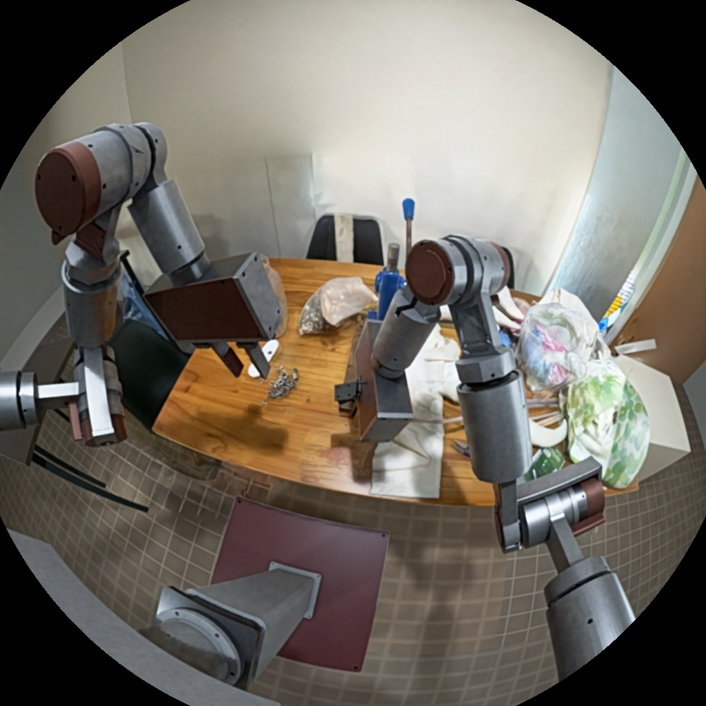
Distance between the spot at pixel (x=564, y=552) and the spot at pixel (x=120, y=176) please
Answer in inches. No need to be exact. 20 in
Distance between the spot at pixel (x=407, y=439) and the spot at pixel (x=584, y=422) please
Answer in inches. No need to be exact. 16 in
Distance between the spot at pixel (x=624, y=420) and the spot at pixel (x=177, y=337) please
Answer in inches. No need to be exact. 36 in
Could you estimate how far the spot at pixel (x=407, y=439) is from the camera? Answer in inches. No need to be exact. 21 in
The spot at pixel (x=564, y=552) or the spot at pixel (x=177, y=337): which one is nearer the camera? The spot at pixel (x=564, y=552)
